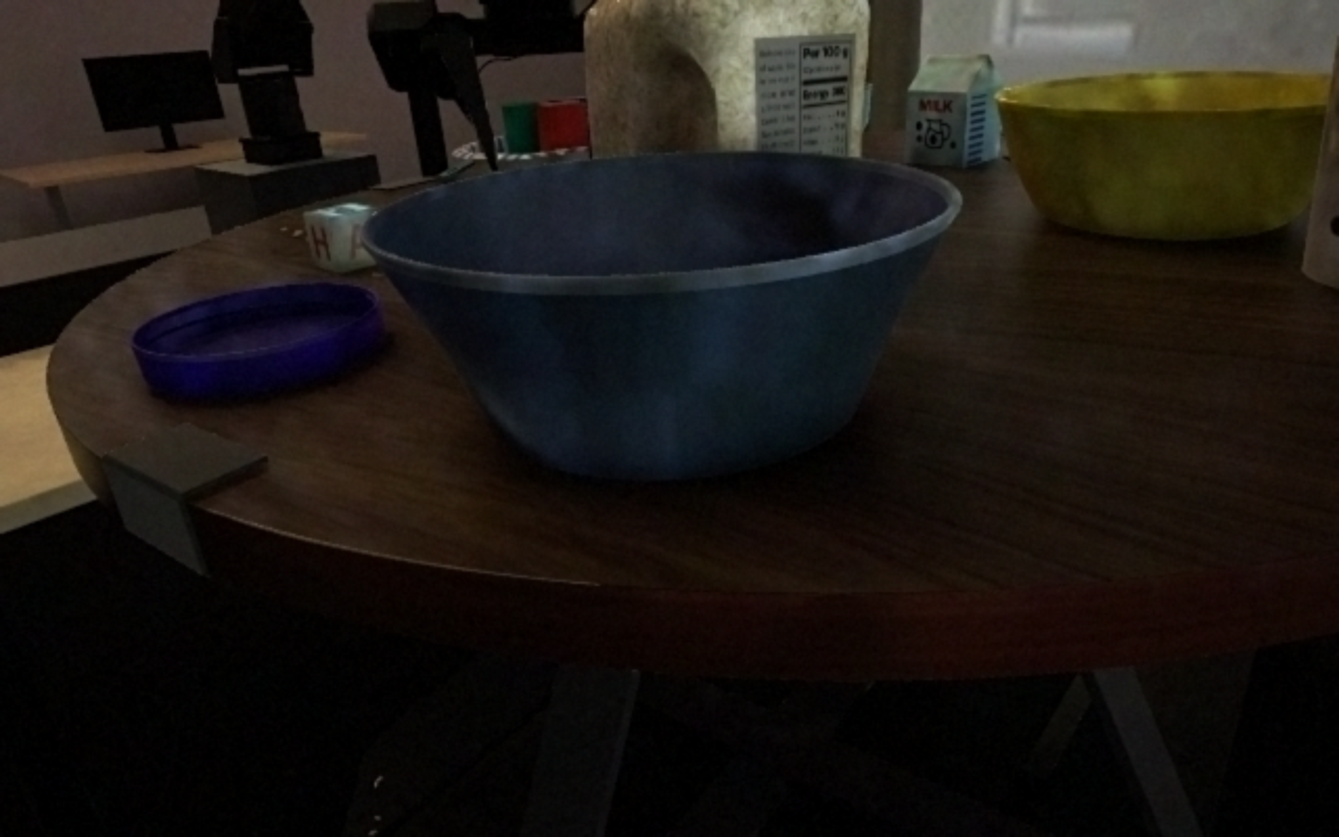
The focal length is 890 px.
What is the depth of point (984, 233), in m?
0.475
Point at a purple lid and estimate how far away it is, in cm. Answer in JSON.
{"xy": [273, 333], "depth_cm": 38.5}
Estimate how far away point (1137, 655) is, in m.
0.201
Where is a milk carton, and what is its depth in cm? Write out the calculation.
Pixel: (938, 101)
Endpoints: (952, 167), (957, 54)
Size in pixels = sqrt((957 - 952)^2 + (167 - 54)^2) = 113 px
Actual size ≈ 8.0 cm
Depth = focal length * actual size / size in pixels = 890 * 8.0 / 113 = 63.0 cm
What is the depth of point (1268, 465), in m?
0.233
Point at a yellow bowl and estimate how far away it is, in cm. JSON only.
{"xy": [1082, 149], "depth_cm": 42.4}
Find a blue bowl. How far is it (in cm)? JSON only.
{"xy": [731, 360], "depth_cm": 21.5}
